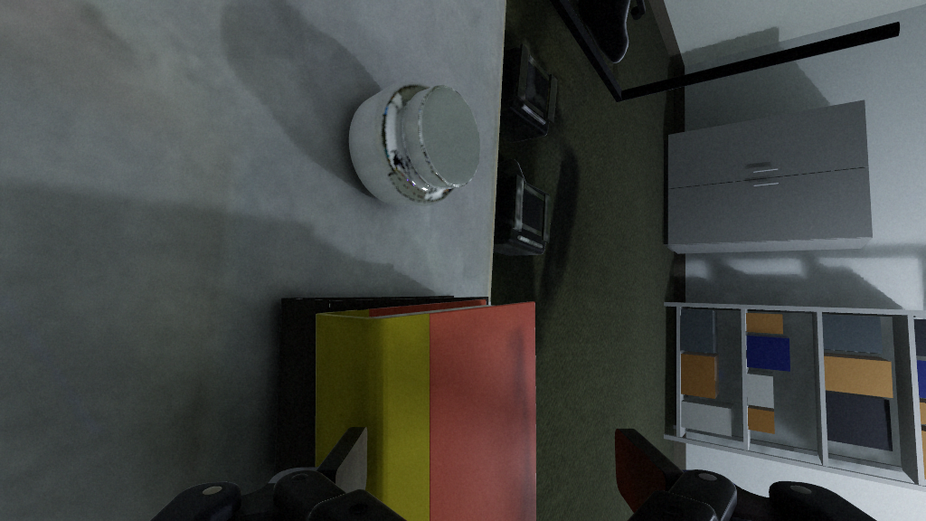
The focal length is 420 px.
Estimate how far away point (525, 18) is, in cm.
147.9
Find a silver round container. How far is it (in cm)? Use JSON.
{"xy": [385, 127], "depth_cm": 24.9}
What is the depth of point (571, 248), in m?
1.77
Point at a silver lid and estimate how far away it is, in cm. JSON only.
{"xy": [438, 134], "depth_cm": 25.6}
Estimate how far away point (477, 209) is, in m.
0.40
